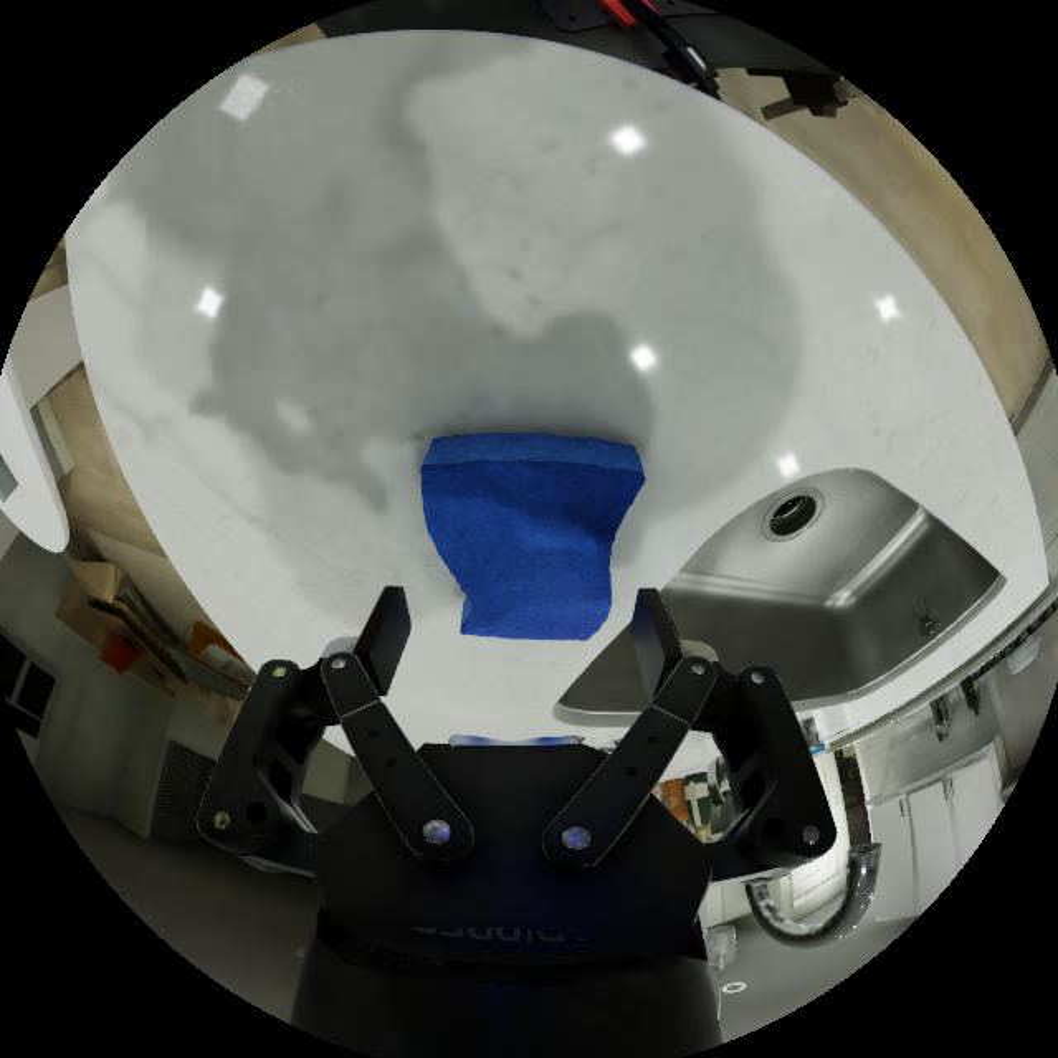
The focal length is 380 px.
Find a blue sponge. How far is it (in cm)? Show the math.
Pixel: (521, 538)
Opposite edges: (428, 533), (614, 539)
Apparent size = √((614 - 428)² + (539 - 533)²) = 186 px
Actual size ≈ 6.9 cm
Depth = focal length · actual size / apparent size = 380 · 6.9 / 186 = 14.1 cm
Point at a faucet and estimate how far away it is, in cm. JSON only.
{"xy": [759, 891], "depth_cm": 29.8}
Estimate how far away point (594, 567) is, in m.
0.150
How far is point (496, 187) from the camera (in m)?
0.074
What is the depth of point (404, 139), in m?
0.061
